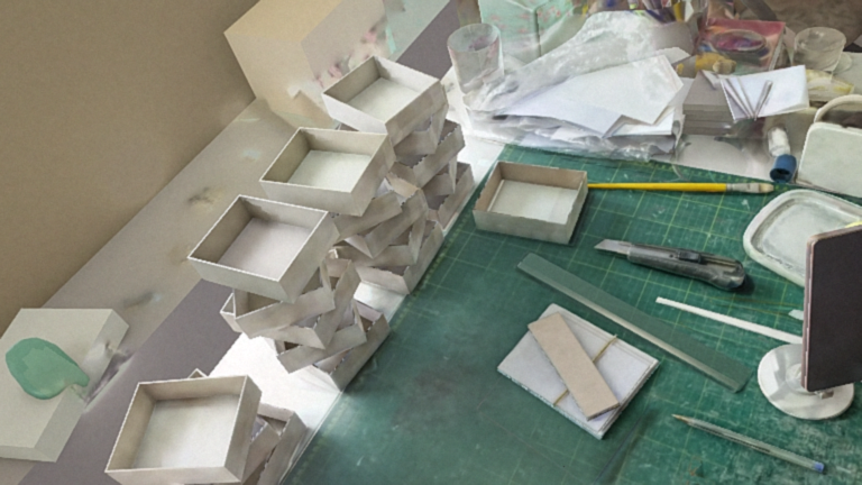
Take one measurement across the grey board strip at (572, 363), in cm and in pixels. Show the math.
True size ≈ 4.2 cm
Edge pixels: (557, 374), (587, 354)
Size in pixels = √((587 − 557)² + (374 − 354)²) = 36 px
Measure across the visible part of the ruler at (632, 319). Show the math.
True size ≈ 30.1 cm
Edge pixels: (522, 260), (745, 380)
Size in pixels = √((745 − 522)² + (380 − 260)²) = 253 px
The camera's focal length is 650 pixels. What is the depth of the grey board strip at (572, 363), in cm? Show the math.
Distance from the camera = focal length × true size ÷ size in pixels = 650 × 4.2 ÷ 36 = 75.8 cm
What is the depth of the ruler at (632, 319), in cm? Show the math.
Distance from the camera = focal length × true size ÷ size in pixels = 650 × 30.1 ÷ 253 = 77.3 cm
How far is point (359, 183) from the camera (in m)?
0.761
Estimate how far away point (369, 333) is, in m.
0.816
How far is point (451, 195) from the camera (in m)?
0.952
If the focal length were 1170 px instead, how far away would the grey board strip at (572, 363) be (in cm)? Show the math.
Distance from the camera = focal length × true size ÷ size in pixels = 1170 × 4.2 ÷ 36 = 136.5 cm
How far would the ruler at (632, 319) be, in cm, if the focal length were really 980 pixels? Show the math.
Distance from the camera = focal length × true size ÷ size in pixels = 980 × 30.1 ÷ 253 = 116.6 cm
